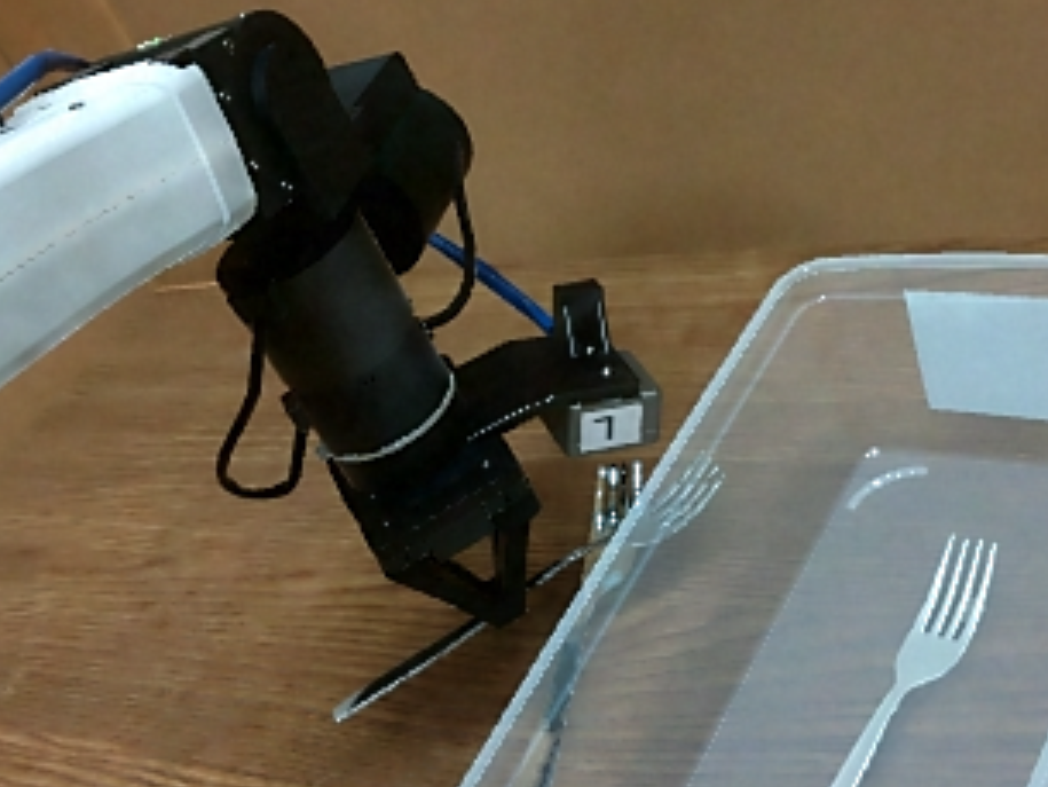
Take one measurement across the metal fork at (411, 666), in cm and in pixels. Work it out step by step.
True span ~ 7.6 cm
Edges: (333, 716), (481, 622)
Span in the image = sqrt((481 - 333)**2 + (716 - 622)**2) = 175 px
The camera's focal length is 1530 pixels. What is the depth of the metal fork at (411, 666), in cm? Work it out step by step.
Distance from the camera = focal length * true span / span in the image = 1530 * 7.6 / 175 = 66.4 cm
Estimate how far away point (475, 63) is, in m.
0.829
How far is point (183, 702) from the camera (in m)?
0.751
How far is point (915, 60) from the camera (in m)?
0.716
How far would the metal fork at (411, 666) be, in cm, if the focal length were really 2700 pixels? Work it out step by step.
Distance from the camera = focal length * true span / span in the image = 2700 * 7.6 / 175 = 117.3 cm
